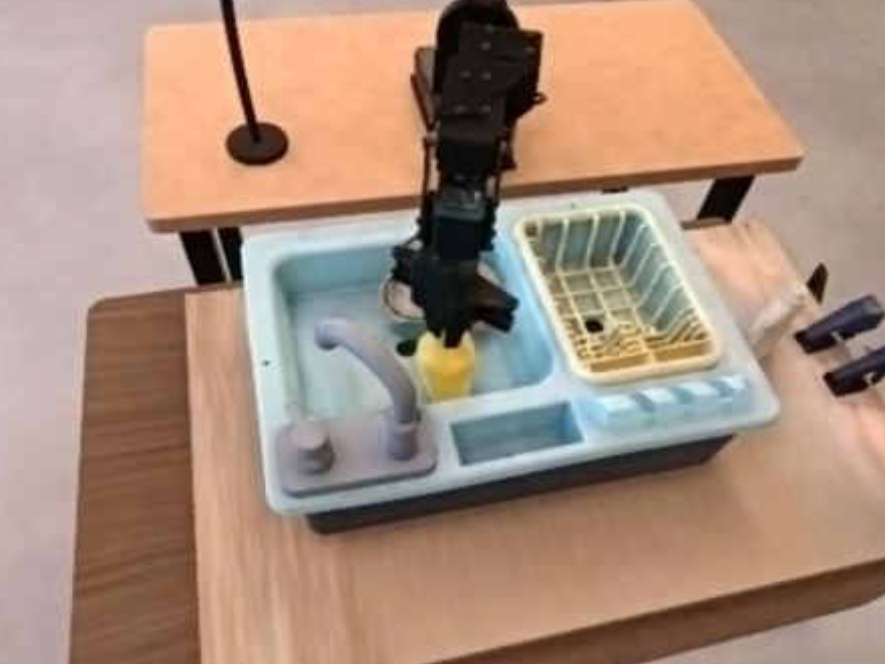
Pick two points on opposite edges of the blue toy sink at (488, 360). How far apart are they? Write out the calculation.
Real size ~ 39.0 cm
Opposite edges: (255, 389), (739, 331)
Size in the image = sqrt((739 - 255)**2 + (389 - 331)**2) = 487 px
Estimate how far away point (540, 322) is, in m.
0.556
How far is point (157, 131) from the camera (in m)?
0.801
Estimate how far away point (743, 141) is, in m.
0.858
